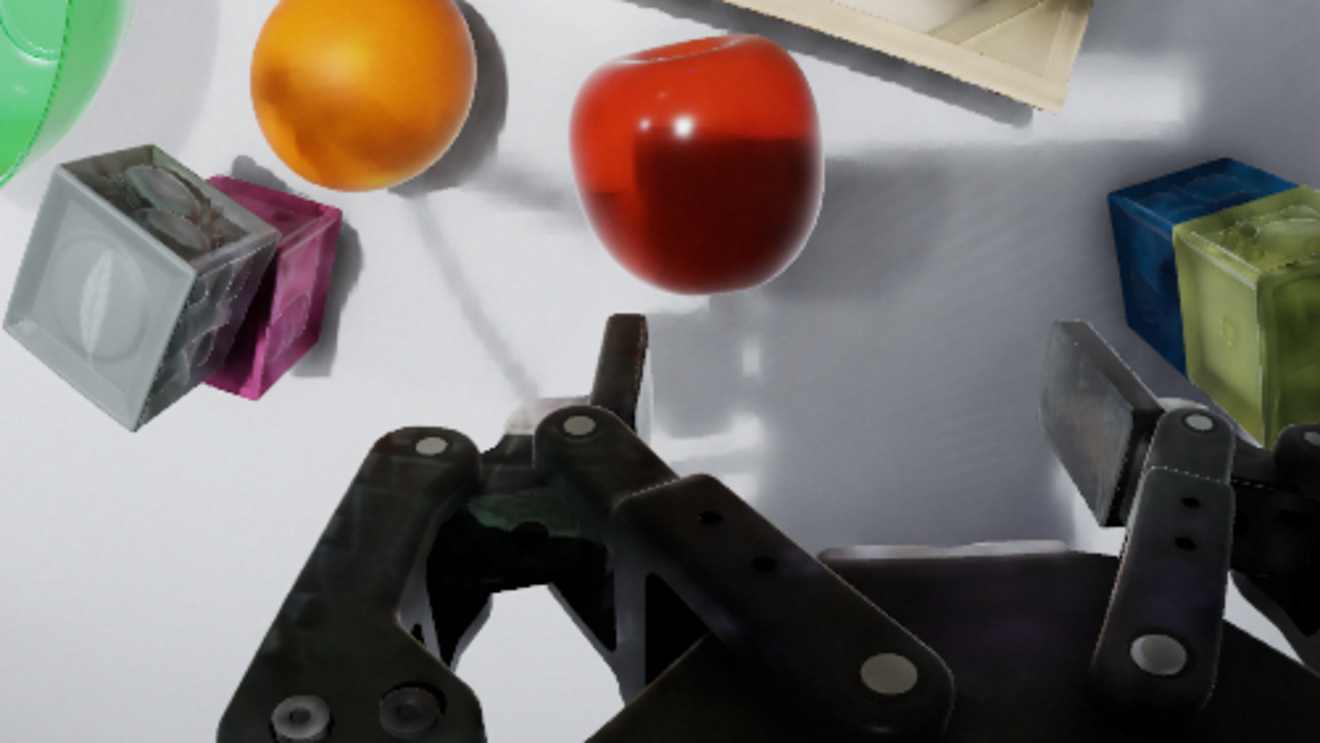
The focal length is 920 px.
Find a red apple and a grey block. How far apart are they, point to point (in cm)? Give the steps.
Red apple: at (723, 151), depth ≈ 23.3 cm
Grey block: at (133, 320), depth ≈ 21.7 cm
Difference in the image plane ≈ 16.3 cm
Depth difference = 23.3 - 21.7 = 1.6 cm
Total distance = sqrt(difference in the image plane^2 + depth difference^2) = sqrt(16.3^2 + 1.6^2) = 16.4 cm
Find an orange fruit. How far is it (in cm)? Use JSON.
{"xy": [391, 48], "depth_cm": 23.4}
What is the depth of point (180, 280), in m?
0.213
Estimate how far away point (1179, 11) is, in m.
0.283
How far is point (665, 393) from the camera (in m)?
0.336
